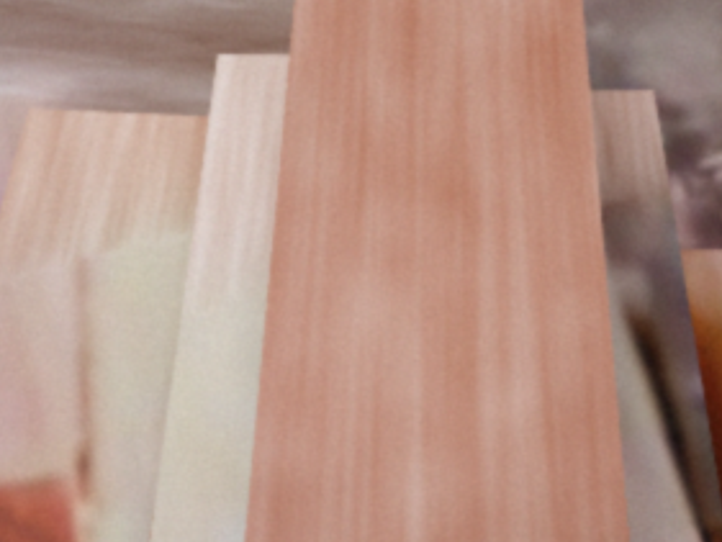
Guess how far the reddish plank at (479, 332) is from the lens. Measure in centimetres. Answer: about 10.7 centimetres
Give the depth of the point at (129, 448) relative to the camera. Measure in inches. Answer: about 6.8 inches
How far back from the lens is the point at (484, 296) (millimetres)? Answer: about 110 millimetres
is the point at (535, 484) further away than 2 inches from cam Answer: yes
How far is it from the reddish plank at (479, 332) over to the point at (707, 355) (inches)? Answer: about 6.6 inches
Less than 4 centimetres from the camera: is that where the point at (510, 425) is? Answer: no
